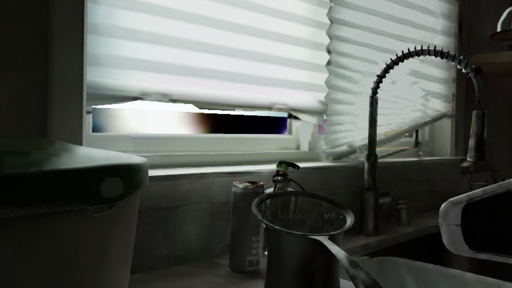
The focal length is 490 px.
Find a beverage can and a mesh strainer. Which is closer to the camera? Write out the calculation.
Beverage can: at (250, 242), depth ≈ 85.1 cm
Mesh strainer: at (356, 272), depth ≈ 35.0 cm
Depths: 35.0 < 85.1
Answer: mesh strainer
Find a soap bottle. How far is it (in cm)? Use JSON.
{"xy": [282, 173], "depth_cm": 98.5}
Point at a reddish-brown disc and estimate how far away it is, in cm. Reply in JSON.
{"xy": [501, 35], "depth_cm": 177.5}
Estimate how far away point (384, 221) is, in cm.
139.6
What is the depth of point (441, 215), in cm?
19.5
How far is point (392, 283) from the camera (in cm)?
111.0
